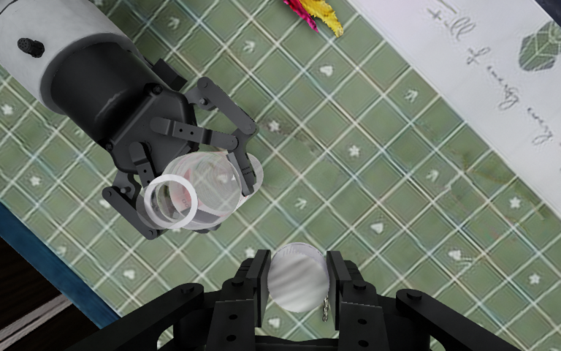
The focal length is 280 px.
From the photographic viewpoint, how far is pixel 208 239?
387 millimetres

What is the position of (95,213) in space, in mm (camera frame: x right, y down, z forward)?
(-263, 55, 394)

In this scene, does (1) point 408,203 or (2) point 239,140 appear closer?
(2) point 239,140

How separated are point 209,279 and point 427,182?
325 mm

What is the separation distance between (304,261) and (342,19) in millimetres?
328

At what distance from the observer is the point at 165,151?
22.6 cm

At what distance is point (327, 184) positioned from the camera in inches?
14.58

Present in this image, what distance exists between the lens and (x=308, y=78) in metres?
0.359

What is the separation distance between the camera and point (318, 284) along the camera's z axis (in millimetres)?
136

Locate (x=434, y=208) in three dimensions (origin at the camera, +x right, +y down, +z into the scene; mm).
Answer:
(202, 44, 364)

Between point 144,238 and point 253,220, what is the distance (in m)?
0.158

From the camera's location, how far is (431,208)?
36.5 cm

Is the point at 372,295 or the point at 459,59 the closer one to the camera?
the point at 372,295

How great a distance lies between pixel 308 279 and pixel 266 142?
0.255 m

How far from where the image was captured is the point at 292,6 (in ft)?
1.090

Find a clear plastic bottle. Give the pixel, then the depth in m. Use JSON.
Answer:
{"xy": [185, 195], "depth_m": 0.160}

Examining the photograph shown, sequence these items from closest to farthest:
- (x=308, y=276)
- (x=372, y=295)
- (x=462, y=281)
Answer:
(x=372, y=295) → (x=308, y=276) → (x=462, y=281)

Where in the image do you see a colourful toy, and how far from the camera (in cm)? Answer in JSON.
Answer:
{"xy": [322, 10], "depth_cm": 34.4}

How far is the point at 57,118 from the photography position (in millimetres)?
385
